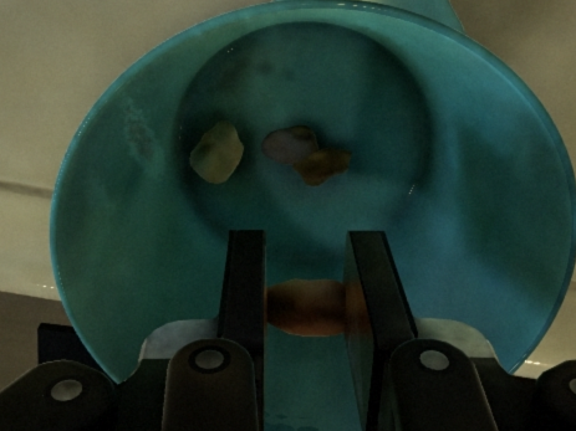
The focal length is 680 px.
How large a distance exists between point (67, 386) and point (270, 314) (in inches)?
2.20

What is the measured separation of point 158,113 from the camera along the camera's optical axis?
15.4 centimetres

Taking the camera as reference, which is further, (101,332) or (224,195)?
(224,195)

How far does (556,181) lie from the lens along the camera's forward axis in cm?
12.3

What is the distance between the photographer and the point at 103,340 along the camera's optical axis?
5.43 inches

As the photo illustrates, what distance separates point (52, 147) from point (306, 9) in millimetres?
102

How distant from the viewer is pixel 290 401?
158 mm

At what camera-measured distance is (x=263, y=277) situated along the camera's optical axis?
116 millimetres

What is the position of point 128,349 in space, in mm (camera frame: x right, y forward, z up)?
(-34, 144, -29)

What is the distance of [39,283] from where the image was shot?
0.201 meters

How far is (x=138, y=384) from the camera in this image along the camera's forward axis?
0.316ft

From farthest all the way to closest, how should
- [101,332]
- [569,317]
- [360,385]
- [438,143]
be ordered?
[569,317] > [438,143] > [101,332] > [360,385]

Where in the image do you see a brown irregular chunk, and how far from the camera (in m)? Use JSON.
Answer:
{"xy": [325, 160], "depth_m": 0.172}

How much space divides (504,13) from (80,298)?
4.74 inches

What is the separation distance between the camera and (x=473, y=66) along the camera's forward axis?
0.119m

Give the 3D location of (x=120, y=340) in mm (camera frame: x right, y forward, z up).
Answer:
(-35, 142, -27)

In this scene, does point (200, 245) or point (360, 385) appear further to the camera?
point (200, 245)

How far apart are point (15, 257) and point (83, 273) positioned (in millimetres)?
73
